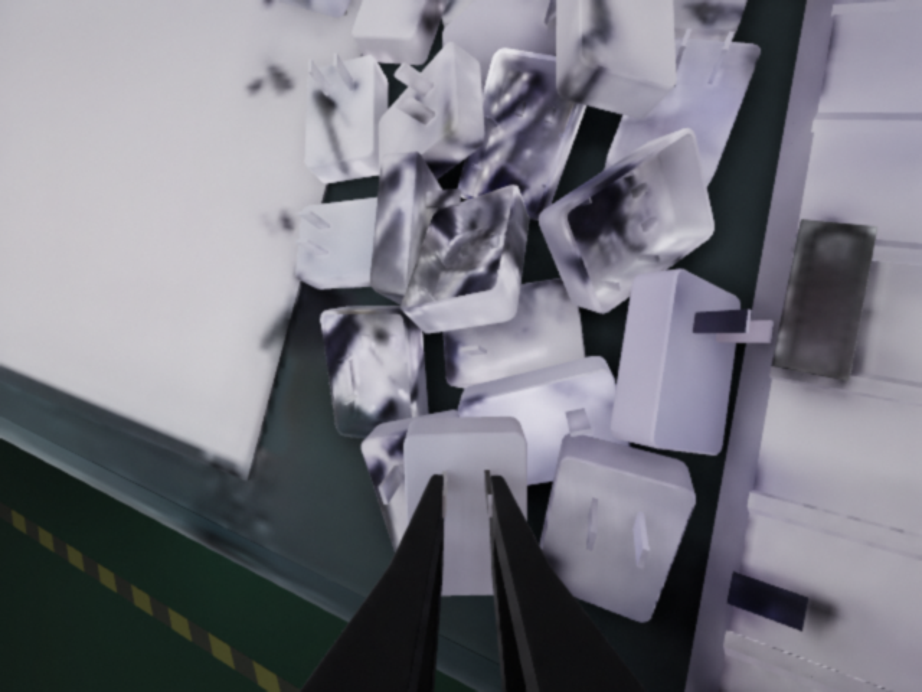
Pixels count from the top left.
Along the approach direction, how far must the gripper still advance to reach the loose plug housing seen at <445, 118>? About 0.091 m.
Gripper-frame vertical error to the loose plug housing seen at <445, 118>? Up 0.089 m.
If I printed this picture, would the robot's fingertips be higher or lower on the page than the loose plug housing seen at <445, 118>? Lower.
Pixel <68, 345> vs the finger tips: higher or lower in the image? Higher.
